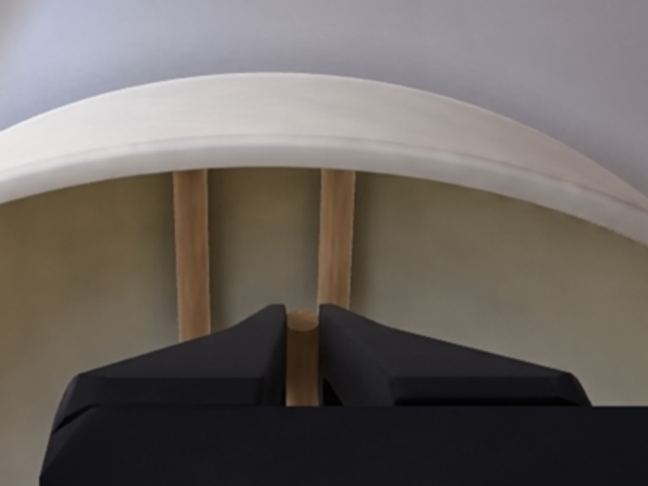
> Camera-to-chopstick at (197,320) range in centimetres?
Around 23.7 centimeters
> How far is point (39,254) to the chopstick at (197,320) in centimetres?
Around 3.8 centimeters
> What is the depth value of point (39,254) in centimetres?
Around 23.3 centimeters
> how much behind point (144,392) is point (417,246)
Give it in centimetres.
Around 13.8 centimeters
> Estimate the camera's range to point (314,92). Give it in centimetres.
Around 20.5 centimeters
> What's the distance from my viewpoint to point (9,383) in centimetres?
Around 25.1 centimeters
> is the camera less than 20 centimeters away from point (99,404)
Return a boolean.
True
